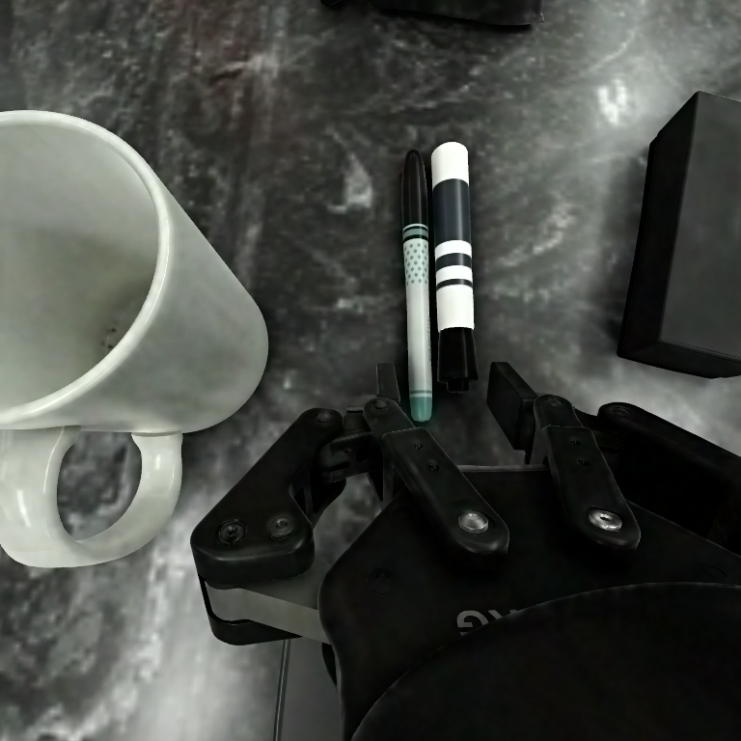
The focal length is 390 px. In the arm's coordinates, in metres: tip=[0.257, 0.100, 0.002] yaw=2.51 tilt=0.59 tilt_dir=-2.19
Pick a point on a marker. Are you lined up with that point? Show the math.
Marker: pixel (458, 287)
Going straight down, the gripper lands at: (434, 383)
Gap right in the image ≈ 0.009 m
Gap up in the image ≈ 0.041 m
Image right, in the arm's axes = (cos(yaw), sin(yaw)) = (cos(2.51), sin(2.51)) = (-0.807, 0.590)
Image up, in the arm's axes = (-sin(yaw), cos(yaw)) = (-0.590, -0.807)
Move = gap right × image right + gap up × image up = 0.009 × (-0.807, 0.590) + 0.041 × (-0.590, -0.807) = (-0.031, -0.028) m
Target = tip + move = (0.257, 0.100) + (-0.031, -0.028) = (0.226, 0.072) m
Length of the move = √((-0.031)² + (-0.028)²) = 0.042 m
Lined up (within 0.02 m)? 0.042 ≥ 0.02, so no
